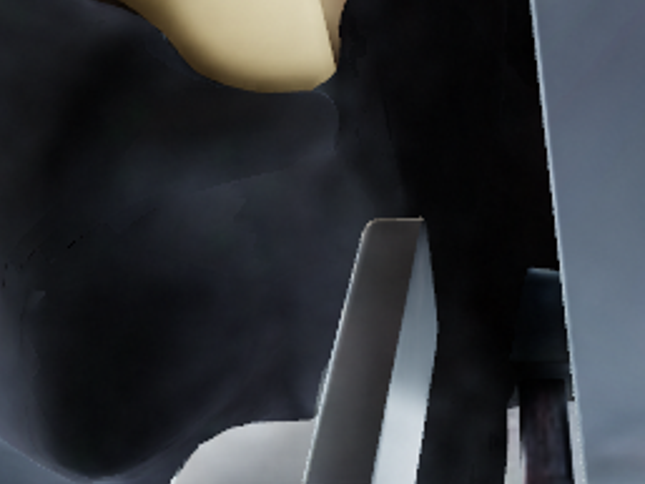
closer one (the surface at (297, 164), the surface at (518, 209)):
surface at (297, 164)
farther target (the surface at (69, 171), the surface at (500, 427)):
surface at (500, 427)
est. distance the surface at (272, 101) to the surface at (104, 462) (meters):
0.083
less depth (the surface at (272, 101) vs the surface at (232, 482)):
surface at (232, 482)
